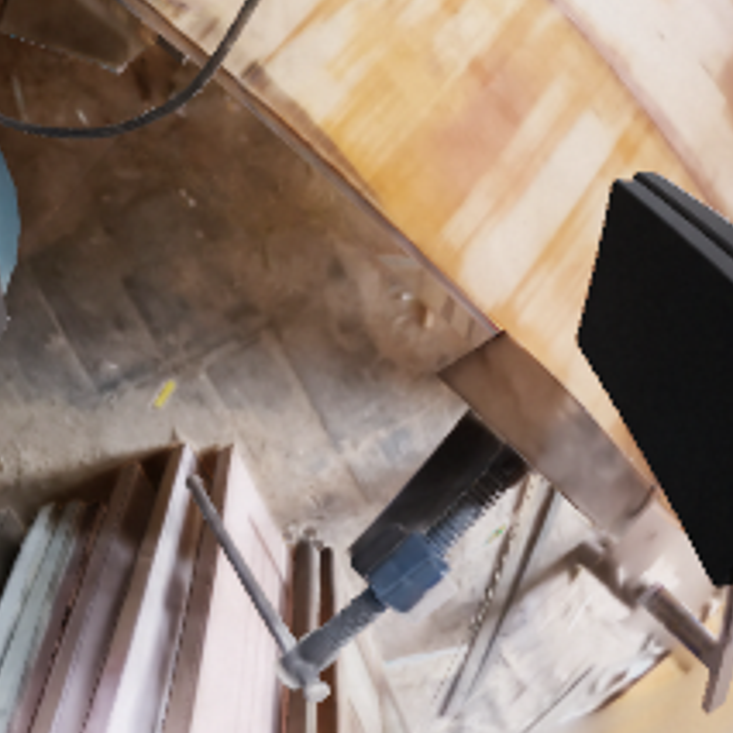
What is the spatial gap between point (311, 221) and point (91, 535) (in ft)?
2.538

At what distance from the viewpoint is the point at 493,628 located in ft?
5.976

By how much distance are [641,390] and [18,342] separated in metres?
1.350

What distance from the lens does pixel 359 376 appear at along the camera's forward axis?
1473 millimetres

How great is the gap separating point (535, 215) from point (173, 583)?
86.6 centimetres

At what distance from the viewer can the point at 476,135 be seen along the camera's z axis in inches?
15.09

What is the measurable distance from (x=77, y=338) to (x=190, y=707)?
77.6cm

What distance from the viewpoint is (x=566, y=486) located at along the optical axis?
17.59 inches

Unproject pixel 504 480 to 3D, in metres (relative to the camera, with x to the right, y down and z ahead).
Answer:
(0.092, 0.077, 0.443)

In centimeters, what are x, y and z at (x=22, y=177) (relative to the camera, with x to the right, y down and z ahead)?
(-65.6, -34.7, 113.4)

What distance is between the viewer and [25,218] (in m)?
1.158

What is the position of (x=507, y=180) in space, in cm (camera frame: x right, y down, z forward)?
(8.8, -11.0, 39.8)

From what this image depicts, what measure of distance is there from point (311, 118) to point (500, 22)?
13.8 cm

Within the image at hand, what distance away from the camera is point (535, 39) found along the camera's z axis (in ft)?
1.248

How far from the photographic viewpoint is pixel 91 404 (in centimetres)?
129.7

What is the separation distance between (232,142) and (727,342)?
4.294 feet

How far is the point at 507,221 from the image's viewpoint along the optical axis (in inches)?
15.93

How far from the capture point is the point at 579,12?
38.6 cm
